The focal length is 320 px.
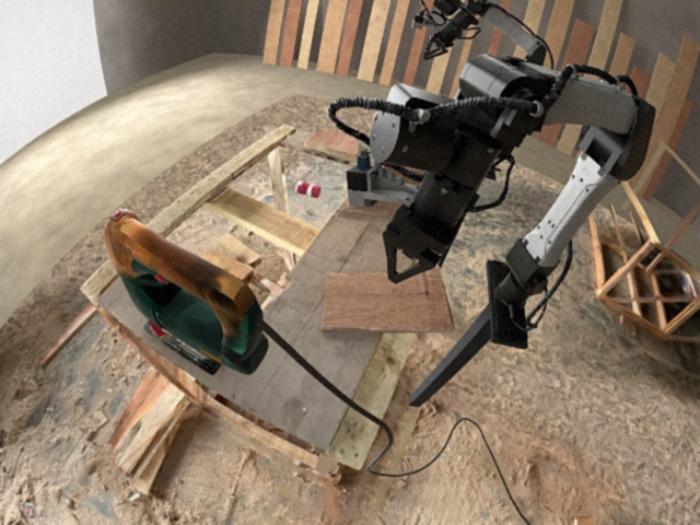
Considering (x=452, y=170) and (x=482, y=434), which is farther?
(x=482, y=434)

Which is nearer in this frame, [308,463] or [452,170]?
[452,170]

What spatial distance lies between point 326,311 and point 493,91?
36.9 centimetres

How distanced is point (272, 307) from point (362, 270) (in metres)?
0.17

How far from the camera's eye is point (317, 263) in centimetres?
54.9

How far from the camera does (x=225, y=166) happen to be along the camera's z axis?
0.72 metres

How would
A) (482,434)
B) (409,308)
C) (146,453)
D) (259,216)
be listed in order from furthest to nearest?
(482,434) → (146,453) → (259,216) → (409,308)

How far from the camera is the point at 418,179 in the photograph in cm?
36.8

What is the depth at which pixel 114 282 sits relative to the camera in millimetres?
465

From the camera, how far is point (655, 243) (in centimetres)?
118.6

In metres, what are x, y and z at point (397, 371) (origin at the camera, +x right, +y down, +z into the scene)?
(0.068, 0.156, 0.432)

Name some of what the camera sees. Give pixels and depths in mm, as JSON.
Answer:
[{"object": "black power cord", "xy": [289, 351], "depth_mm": 287}, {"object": "brown wooden plank", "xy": [411, 311], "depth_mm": 489}]

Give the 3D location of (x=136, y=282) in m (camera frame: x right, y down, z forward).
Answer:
(-0.245, 0.023, 0.305)

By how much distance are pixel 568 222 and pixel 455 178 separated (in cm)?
25.7

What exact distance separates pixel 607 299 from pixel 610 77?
1.91 meters

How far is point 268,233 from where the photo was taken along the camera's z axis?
62.9cm

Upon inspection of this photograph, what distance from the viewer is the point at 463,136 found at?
0.27 m

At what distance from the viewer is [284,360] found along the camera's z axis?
42.1cm
